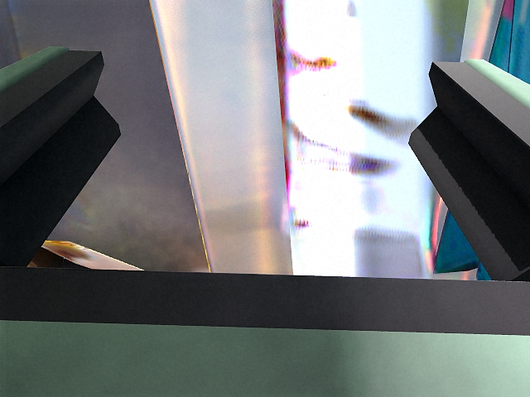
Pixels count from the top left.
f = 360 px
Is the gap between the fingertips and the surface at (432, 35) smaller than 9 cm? no
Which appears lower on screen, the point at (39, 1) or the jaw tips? the jaw tips
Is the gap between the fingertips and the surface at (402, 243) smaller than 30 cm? yes
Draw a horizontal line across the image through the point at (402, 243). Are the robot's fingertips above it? yes
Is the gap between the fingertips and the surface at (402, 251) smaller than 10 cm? no
